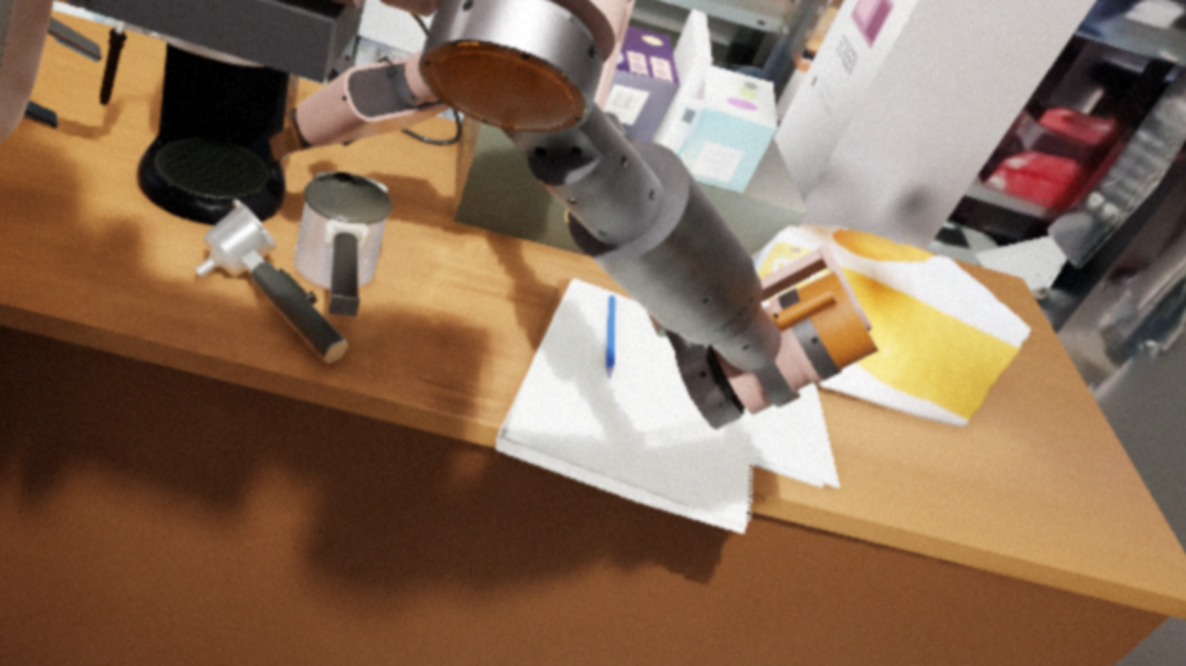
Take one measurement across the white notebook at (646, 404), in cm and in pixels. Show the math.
True size ≈ 23.2 cm
Endpoints: (531, 362), (754, 444)
Size in pixels = √((754 − 531)² + (444 − 362)²) = 238 px
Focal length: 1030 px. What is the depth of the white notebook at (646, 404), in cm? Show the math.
Depth = focal length × true size ÷ size in pixels = 1030 × 23.2 ÷ 238 = 100.4 cm
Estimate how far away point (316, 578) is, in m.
1.143
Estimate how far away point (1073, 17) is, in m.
1.068
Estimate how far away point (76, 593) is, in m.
1.207
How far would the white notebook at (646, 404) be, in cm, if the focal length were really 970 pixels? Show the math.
Depth = focal length × true size ÷ size in pixels = 970 × 23.2 ÷ 238 = 94.6 cm
